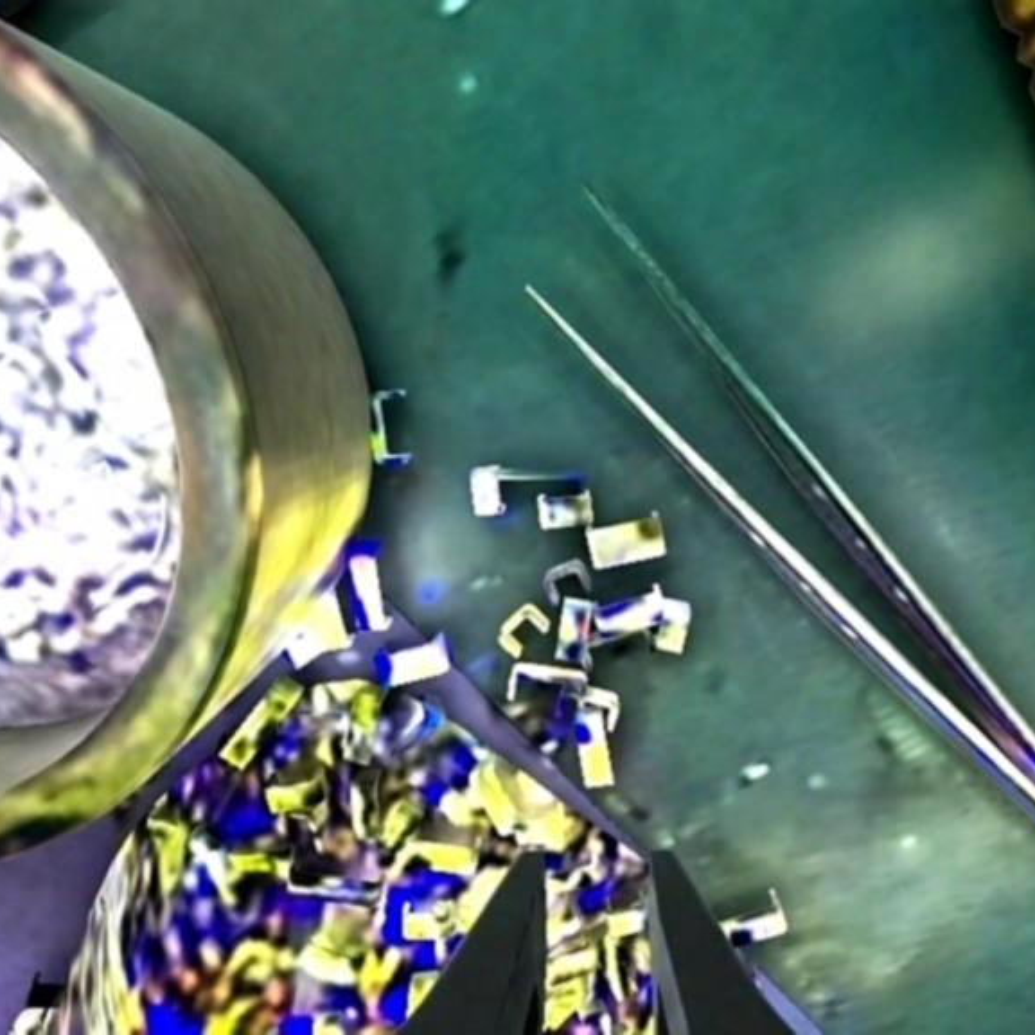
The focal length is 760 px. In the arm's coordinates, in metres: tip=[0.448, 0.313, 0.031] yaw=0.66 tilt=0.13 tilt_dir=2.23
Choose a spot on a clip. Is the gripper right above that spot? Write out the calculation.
Clip: at (595, 762)
Going straight down, the gripper lands at: (597, 769)
Error right in the picture ≈ 0.000 m
Error up in the picture ≈ 0.001 m
Picture right, in the arm's axes = (cos(yaw), sin(yaw)) = (cos(0.66), sin(0.66)) = (0.790, 0.613)
Picture up, in the arm's axes = (-sin(yaw), cos(yaw)) = (-0.613, 0.790)
Move = error right · picture right + error up · picture up = 0.000 · (0.790, 0.613) + 0.001 · (-0.613, 0.790) = (-0.001, 0.001) m
Target = tip + move = (0.448, 0.313) + (-0.001, 0.001) = (0.447, 0.314) m
Distance to move = √((-0.001)² + 0.001²) = 0.001 m
Lined up (within 0.02 m)? 0.001 < 0.02, so yes
